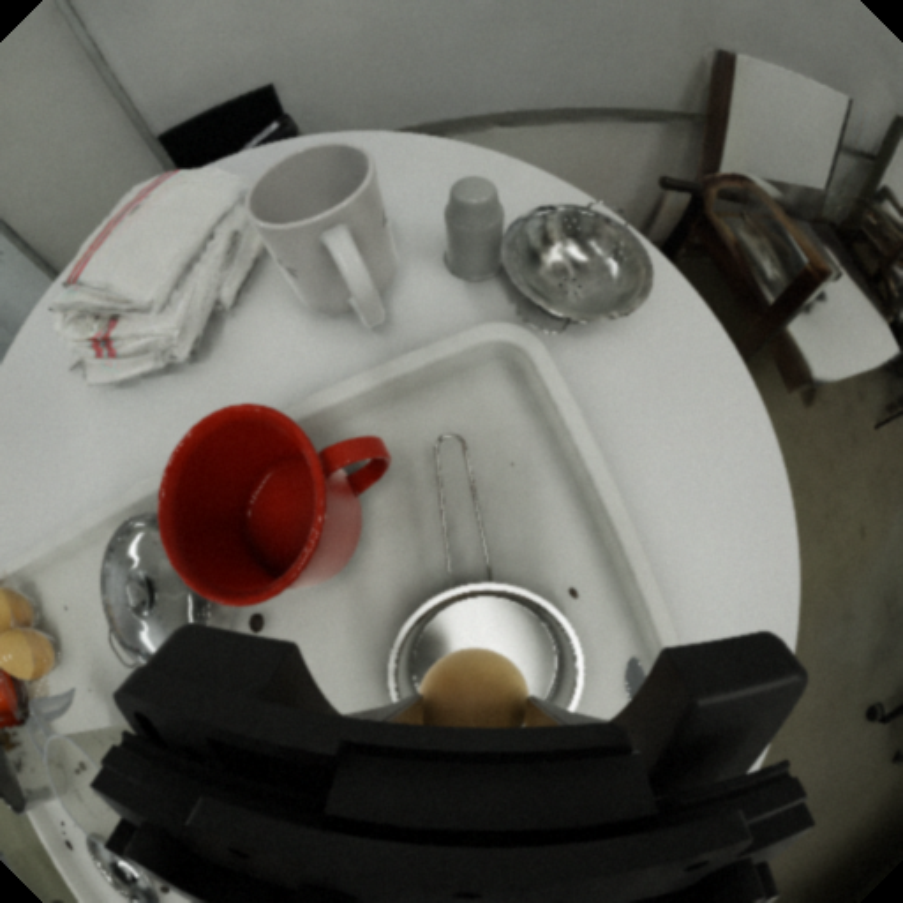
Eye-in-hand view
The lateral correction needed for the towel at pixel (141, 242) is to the left.
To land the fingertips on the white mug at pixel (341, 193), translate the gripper 3.9 in to the left, 9.2 in up and 7.2 in forward.
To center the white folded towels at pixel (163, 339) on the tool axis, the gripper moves 8.5 in to the left and 5.4 in up.
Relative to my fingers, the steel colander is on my right.
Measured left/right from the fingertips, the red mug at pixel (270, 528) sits 5.0 in to the left.
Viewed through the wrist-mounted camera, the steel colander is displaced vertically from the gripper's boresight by 7.5 in up.
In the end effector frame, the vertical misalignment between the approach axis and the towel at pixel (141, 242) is 8.4 in up.
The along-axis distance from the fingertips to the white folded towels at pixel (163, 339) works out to 5.1 in.
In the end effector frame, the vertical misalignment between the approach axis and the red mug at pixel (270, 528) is 0.6 in up.
